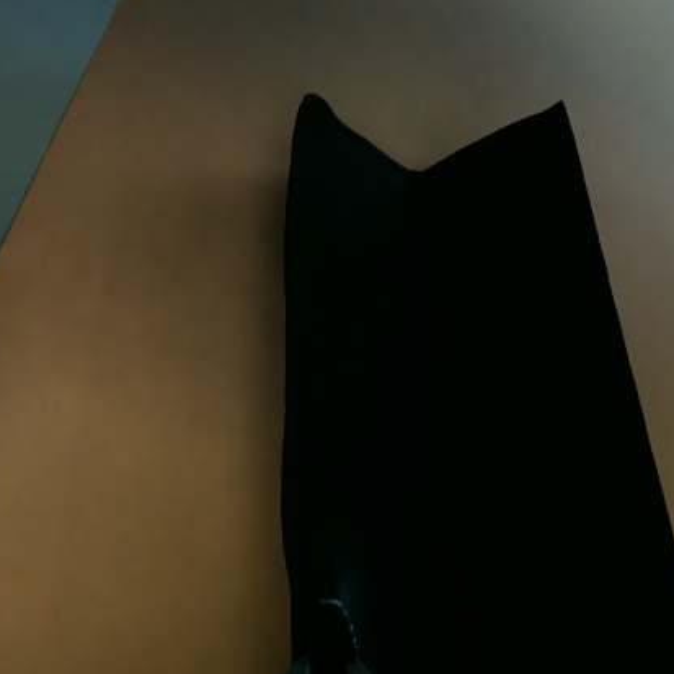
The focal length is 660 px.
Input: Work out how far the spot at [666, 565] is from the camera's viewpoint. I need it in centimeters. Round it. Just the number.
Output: 20
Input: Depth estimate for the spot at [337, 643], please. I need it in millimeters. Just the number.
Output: 167
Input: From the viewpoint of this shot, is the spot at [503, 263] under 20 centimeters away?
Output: no
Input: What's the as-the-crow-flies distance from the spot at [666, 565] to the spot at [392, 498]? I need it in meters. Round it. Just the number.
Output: 0.09
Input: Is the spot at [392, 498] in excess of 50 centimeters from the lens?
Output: no
